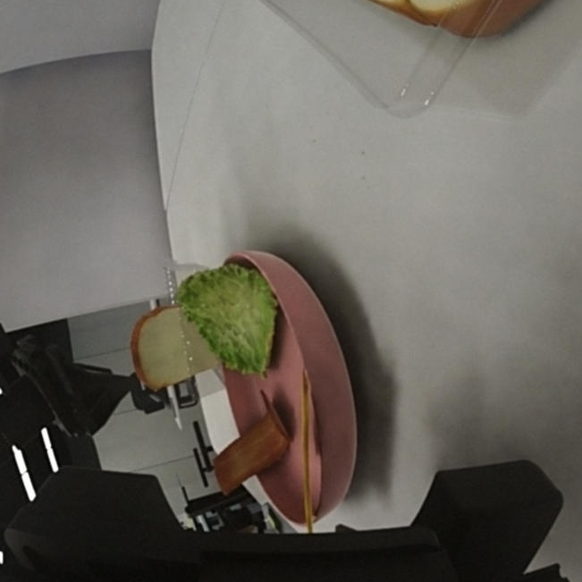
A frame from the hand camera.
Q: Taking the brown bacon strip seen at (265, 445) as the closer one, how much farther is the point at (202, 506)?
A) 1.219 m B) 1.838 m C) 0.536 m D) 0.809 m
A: A) 1.219 m
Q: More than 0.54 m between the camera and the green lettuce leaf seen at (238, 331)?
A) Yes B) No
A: B) No
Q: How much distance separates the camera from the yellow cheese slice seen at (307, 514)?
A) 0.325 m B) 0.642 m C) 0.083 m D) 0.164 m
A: D) 0.164 m
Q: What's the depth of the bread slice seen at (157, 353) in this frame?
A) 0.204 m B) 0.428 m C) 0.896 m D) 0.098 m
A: B) 0.428 m
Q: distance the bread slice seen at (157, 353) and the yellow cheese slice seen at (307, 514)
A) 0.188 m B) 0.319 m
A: B) 0.319 m
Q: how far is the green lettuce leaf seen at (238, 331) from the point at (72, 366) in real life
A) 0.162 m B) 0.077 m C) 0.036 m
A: A) 0.162 m
